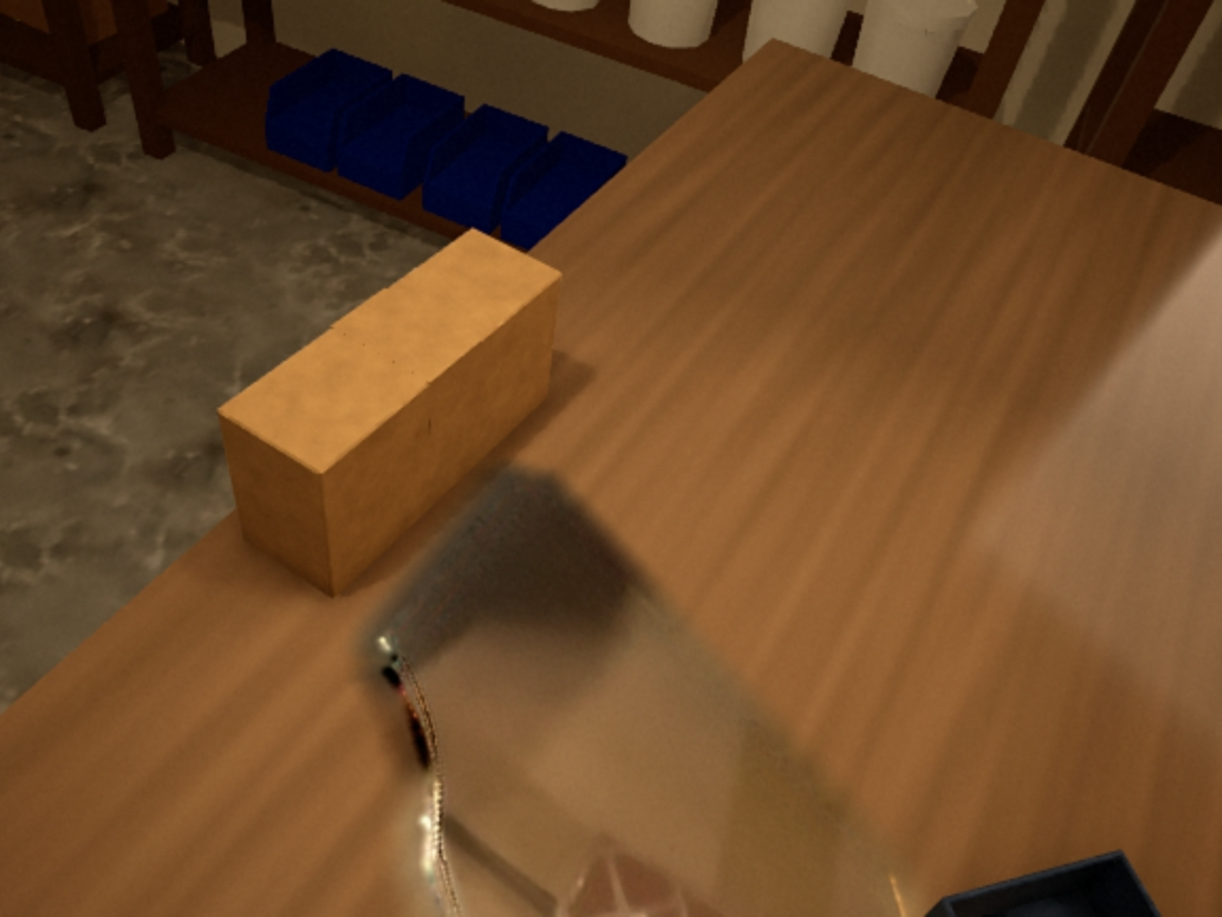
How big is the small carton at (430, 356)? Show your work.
Real size ~ 21.1 cm
Edges: (242, 536), (534, 259)
Size in the image = sqrt((534 - 242)**2 + (536 - 259)**2) = 402 px
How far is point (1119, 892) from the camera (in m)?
0.44
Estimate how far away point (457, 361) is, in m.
0.51
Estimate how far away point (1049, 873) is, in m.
0.43
